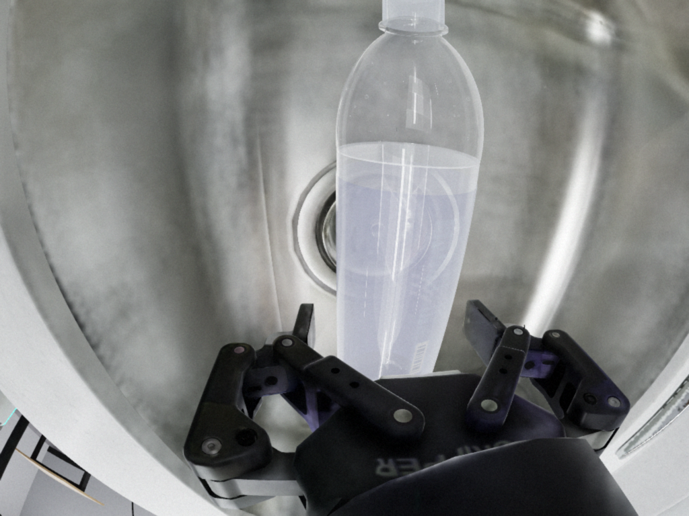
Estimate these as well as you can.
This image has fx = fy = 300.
Find the distance between the clear water bottle at pixel (406, 308) and the tap plate at pixel (624, 448). Use cm. No need to be exact.
Answer: The distance is about 23 cm.
Find the distance between the point at (84, 136) and the point at (521, 416). Use cm. No need to be exact.
Answer: The distance is about 16 cm.
Find the distance between the point at (153, 4) and the point at (85, 297). Use cm. No need to be exact.
Answer: The distance is about 13 cm.
Find the distance between the point at (294, 44) and the point at (245, 25). Use cm. No need to be exact.
Answer: The distance is about 3 cm.
Say the depth of the point at (84, 136). Use cm. No need to be exact.
Answer: Close to 7 cm.
Camera distance of the tap plate at pixel (624, 448)? Use cm. No need to be exact.
Answer: It's about 13 cm away.
